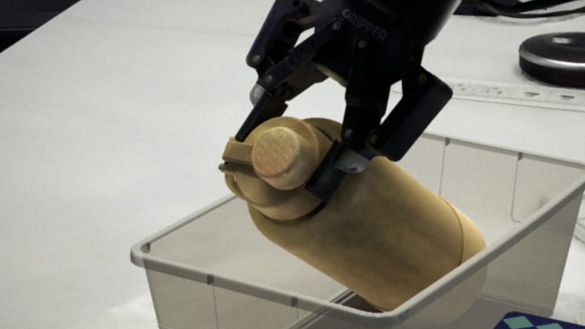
Input: Looking at this photo, is the point at 23,254 or the black round conference microphone @ 571,67 farther from where the picture was taken?
Output: black round conference microphone @ 571,67
Input: which one closer to camera, the point at 158,3 or the point at 522,131?
Output: point at 522,131
Input: camera to the point at 523,94 distance pls
(in metres) Just the number.
Output: 1.83
Input: how far the point at 575,273 from the black round conference microphone @ 571,67
(in metres) Just the number.
Output: 0.50
Input: What distance is the point at 518,64 from the camera at, in metres? Just the number.
Output: 1.94
Input: How far from the point at 522,131 is the point at 57,225, in metres? Just the number.
Output: 0.50
Input: Find the real distance, not the image one, between the point at 518,64 and the point at 523,94. (in metres) Just the number.
Output: 0.12
Input: In the actual world, the point at 158,3 is how far from the point at 23,254, in metres? Just the number.
Output: 0.82
